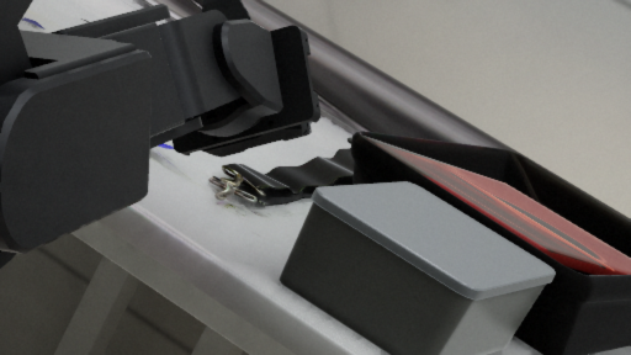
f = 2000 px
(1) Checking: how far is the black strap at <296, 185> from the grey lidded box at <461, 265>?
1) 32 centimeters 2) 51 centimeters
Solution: 1) 32 centimeters
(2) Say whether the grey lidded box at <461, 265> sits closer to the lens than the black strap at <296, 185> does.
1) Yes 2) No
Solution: 1) Yes
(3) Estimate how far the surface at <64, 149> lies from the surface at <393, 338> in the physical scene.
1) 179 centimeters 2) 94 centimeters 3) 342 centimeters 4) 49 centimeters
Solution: 4) 49 centimeters
